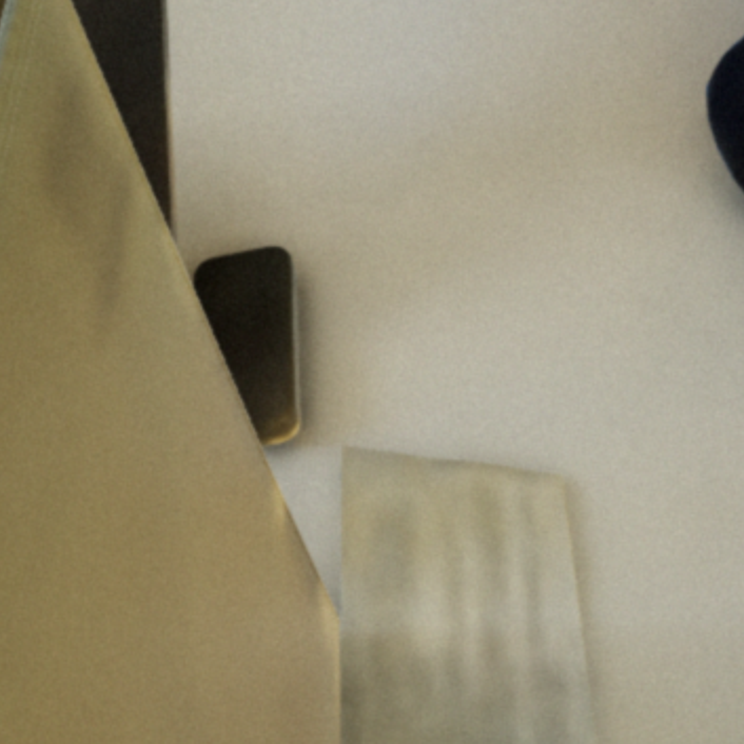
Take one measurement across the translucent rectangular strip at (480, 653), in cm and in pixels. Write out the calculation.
Actual size ≈ 7.2 cm
Opposite edges: (341, 655), (585, 653)
Apparent size = sqrt((585 - 341)^2 + (655 - 653)^2) = 244 px
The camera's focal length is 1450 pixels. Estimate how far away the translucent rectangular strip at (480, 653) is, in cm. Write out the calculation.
Depth = focal length * actual size / apparent size = 1450 * 7.2 / 244 = 42.8 cm
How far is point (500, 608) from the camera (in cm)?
43.8
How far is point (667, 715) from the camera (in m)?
0.409
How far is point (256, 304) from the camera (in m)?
0.515
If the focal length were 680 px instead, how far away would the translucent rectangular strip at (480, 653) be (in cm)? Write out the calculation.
Depth = focal length * actual size / apparent size = 680 * 7.2 / 244 = 20.1 cm
